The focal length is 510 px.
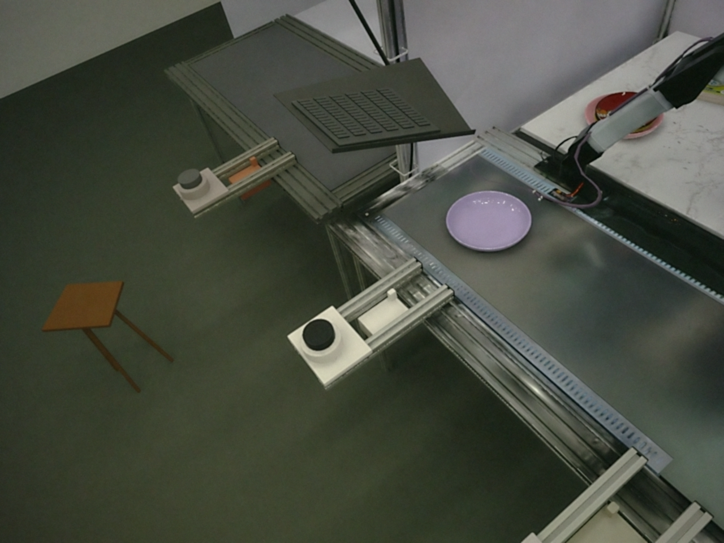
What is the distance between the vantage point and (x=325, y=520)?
162.8cm

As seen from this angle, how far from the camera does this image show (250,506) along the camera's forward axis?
1695mm

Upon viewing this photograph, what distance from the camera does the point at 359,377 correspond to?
1.932 m

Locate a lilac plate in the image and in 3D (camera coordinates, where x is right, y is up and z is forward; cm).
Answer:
(512, 218), at (37.1, 13.0, 126.3)

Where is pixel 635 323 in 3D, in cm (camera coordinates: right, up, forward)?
(54.9, -10.5, 103.2)

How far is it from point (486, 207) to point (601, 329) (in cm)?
42.0

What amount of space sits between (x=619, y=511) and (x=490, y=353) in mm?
346

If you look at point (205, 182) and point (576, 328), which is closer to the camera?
point (576, 328)

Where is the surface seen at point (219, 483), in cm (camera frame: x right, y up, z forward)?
(-49.0, -72.7, 176.3)

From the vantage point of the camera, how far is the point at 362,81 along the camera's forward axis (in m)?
1.057

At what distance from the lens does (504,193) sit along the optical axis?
50.76 inches

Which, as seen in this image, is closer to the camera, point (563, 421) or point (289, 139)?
point (563, 421)

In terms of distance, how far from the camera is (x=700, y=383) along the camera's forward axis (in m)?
0.934

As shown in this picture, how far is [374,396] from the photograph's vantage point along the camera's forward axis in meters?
1.872

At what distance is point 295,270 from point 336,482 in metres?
0.978

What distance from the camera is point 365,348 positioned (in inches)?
41.69

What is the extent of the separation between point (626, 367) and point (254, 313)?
5.169 feet

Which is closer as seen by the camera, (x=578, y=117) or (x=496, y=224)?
(x=496, y=224)
